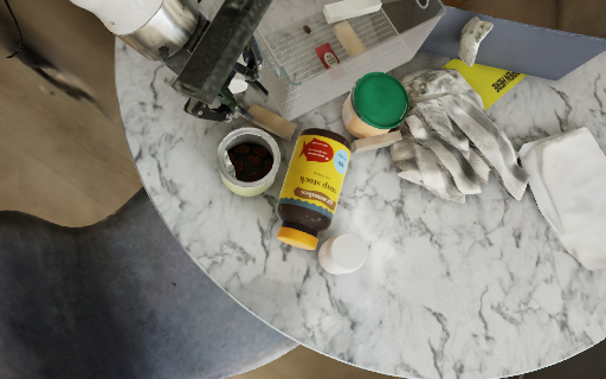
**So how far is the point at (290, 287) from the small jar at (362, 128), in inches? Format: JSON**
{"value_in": 10.0}

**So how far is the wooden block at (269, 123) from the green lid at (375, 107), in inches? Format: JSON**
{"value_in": 6.3}

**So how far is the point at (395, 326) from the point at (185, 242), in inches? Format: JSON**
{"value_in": 12.8}

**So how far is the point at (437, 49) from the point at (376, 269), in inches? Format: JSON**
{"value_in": 14.8}

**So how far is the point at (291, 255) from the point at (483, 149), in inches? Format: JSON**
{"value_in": 13.1}

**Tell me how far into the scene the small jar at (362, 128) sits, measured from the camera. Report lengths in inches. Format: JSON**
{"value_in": 24.9}

